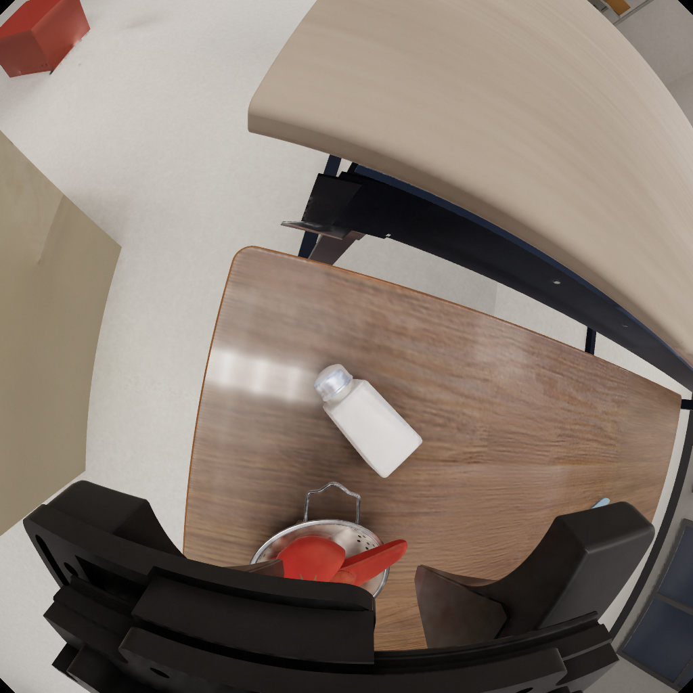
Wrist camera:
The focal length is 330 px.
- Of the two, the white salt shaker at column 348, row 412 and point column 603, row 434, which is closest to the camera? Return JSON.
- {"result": "white salt shaker at column 348, row 412"}
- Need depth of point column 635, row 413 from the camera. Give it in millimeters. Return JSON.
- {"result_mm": 338}
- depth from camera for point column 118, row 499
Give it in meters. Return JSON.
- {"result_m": 0.044}
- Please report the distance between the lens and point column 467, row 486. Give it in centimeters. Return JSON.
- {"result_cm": 25.6}
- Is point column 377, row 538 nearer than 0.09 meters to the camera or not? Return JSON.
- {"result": false}
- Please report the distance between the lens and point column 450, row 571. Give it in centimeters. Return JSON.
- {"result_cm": 25.3}
